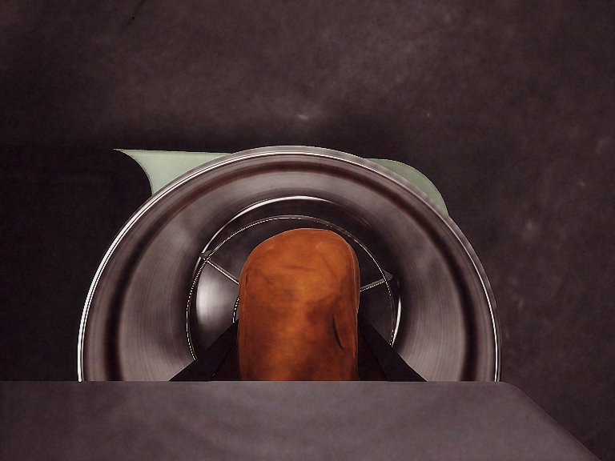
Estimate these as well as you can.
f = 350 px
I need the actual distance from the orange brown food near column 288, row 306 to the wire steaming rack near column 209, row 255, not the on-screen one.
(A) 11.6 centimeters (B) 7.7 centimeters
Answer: (B)
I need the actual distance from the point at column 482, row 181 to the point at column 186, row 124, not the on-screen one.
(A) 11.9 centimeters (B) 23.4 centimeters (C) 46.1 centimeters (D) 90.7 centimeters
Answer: (B)
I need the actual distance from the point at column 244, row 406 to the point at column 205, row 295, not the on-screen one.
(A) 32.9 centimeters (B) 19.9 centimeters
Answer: (B)
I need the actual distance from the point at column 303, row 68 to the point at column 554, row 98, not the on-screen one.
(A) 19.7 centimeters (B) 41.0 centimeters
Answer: (A)
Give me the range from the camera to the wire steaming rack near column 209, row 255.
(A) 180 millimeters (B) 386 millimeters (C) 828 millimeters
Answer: (A)
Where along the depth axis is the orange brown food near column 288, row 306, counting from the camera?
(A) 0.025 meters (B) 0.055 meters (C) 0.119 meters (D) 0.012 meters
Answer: (C)
